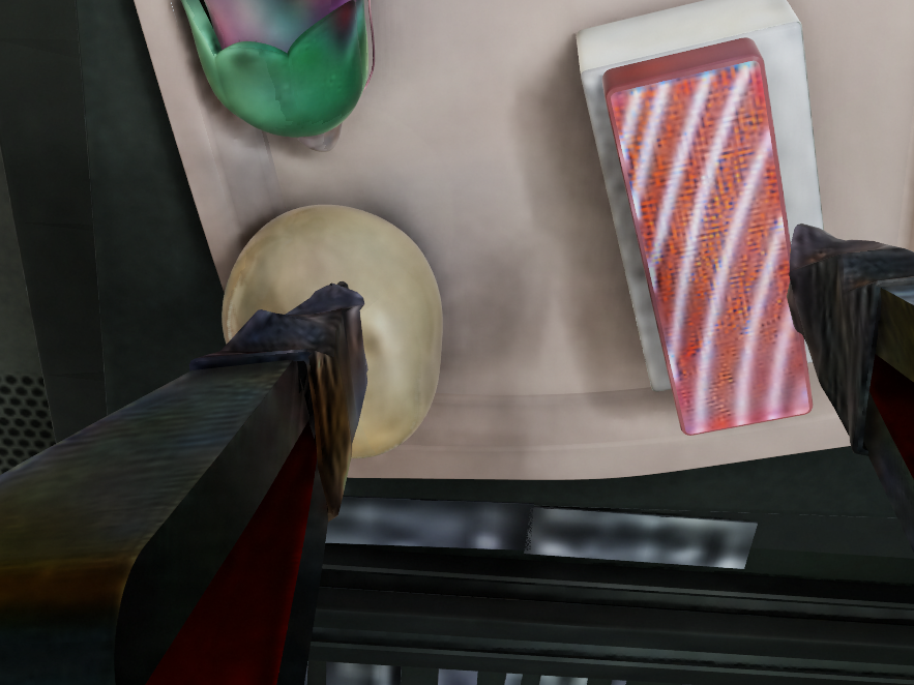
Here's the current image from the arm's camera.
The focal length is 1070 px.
**The gripper tips — how far from the spot at column 218, row 17 (centimetres)? Digits only.**
7.2

